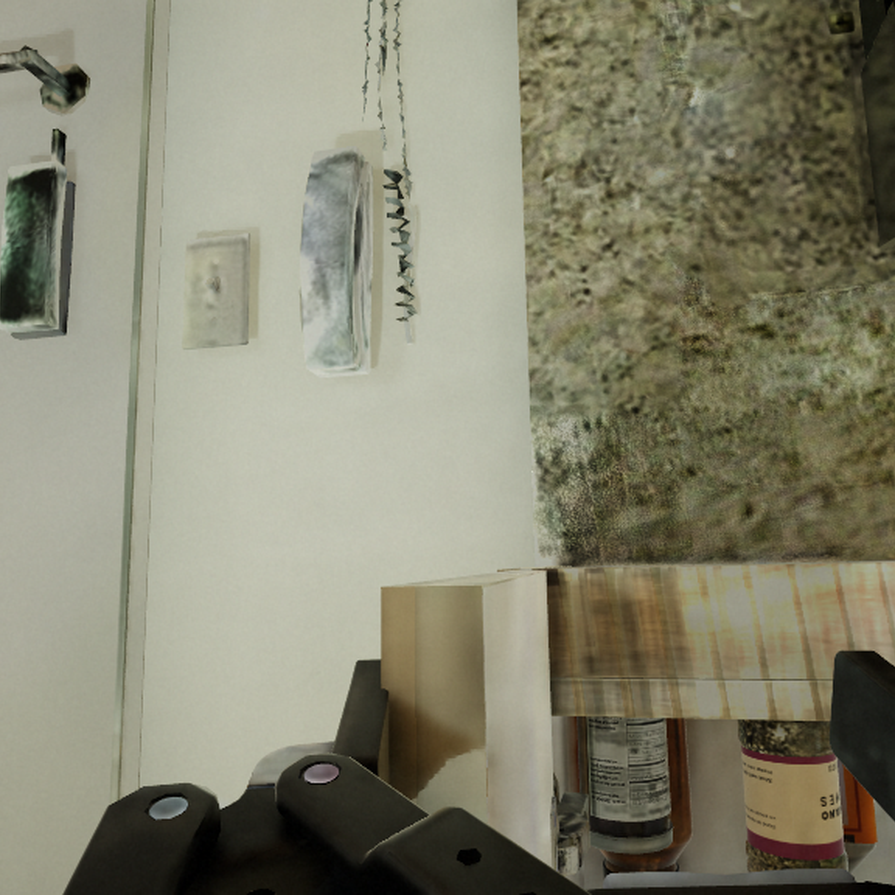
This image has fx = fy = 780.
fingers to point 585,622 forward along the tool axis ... 206 mm
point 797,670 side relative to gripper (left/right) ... right
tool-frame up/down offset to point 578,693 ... 103 mm down
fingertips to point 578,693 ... 224 mm
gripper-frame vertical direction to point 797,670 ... down
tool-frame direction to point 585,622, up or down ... down
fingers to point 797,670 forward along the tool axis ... 180 mm
